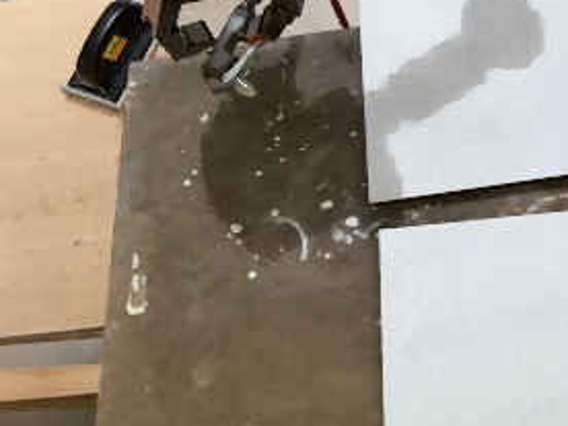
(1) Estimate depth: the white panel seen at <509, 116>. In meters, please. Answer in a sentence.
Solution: From where the picture was taken, the white panel seen at <509, 116> is about 1.24 metres away.
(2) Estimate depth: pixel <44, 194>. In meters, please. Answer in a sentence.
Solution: From where the picture was taken, pixel <44, 194> is about 1.70 metres away.
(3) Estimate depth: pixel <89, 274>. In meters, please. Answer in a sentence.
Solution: From where the picture was taken, pixel <89, 274> is about 1.62 metres away.
